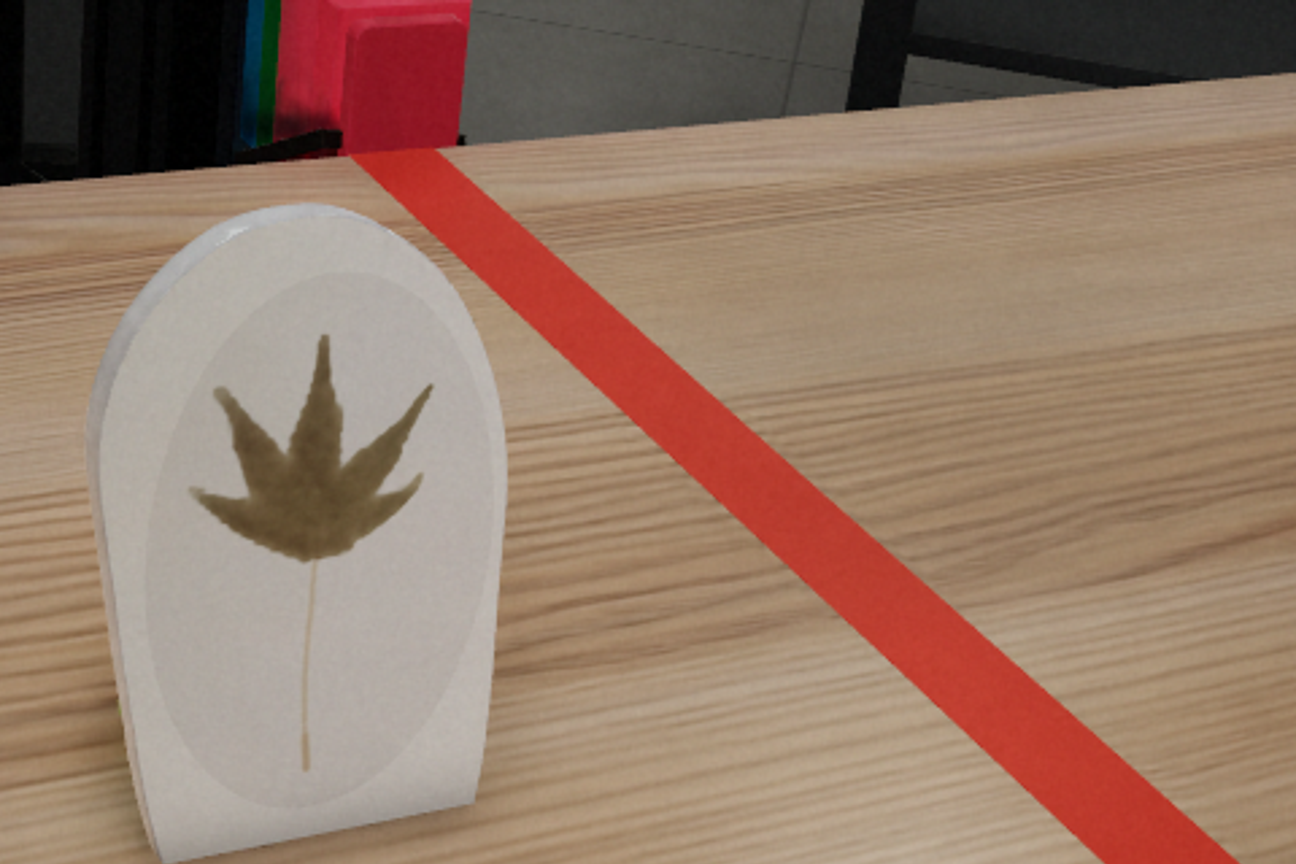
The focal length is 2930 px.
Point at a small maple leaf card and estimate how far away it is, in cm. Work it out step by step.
Location: (290, 481)
Opposite edges: (97, 552), (507, 495)
Size in the image = √((507 - 97)² + (552 - 495)²) = 414 px
True size ≈ 5.8 cm
Depth = focal length · true size / size in the image = 2930 · 5.8 / 414 = 41.0 cm
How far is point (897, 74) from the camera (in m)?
2.235
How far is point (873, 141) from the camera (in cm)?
67.3
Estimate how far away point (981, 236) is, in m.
0.632
